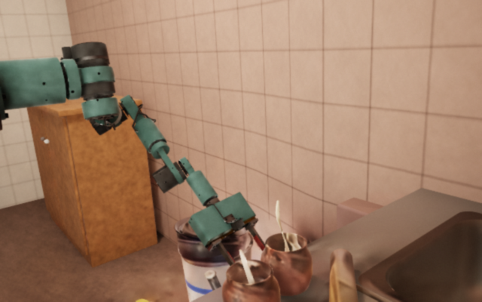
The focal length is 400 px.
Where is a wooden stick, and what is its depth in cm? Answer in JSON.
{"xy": [343, 265], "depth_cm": 64.1}
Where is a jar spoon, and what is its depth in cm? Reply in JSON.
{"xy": [242, 256], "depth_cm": 51.1}
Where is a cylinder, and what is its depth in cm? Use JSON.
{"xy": [212, 273], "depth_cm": 118.3}
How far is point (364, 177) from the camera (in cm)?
117.1
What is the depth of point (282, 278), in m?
0.614
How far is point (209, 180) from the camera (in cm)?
196.8
